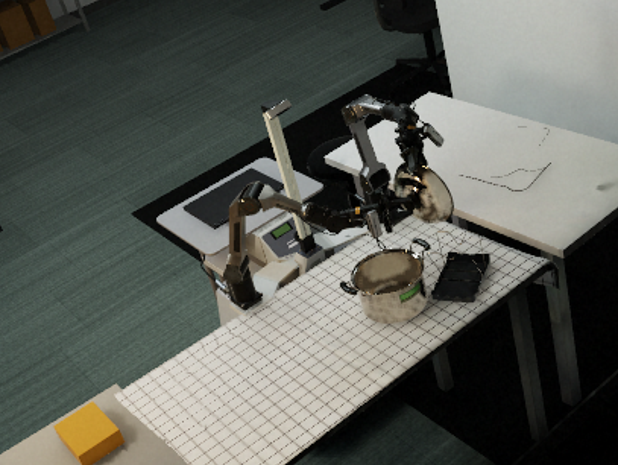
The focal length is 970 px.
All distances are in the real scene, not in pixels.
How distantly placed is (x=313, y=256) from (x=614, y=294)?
137.0 centimetres

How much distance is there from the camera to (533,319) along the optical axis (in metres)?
3.887

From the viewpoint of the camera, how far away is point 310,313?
3034 mm

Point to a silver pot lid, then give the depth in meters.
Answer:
(436,205), 2.804 meters

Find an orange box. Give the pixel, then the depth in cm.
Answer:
[82, 430], 275.9 cm

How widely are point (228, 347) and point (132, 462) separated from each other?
1.584 ft

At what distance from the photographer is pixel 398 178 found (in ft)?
9.371

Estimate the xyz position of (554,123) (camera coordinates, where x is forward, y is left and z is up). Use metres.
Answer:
(4.495, -1.150, 0.507)

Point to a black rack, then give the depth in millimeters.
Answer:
(468, 278), 2979 millimeters

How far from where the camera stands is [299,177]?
3649mm

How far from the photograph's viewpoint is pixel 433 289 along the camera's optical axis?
2.955 meters

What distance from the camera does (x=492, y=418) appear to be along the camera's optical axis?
137.88 inches

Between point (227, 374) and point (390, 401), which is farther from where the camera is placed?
point (390, 401)

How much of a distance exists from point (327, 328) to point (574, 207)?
3.029 feet

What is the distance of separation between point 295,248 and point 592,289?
1346 mm

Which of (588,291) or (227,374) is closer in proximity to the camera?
(227,374)

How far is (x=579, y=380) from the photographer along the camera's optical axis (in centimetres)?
342.4

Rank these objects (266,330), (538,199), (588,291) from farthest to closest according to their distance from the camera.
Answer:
(588,291) > (538,199) > (266,330)

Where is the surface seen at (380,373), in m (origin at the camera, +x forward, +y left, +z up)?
(2.726, -0.201, -0.394)

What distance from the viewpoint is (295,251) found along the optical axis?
3.385 meters
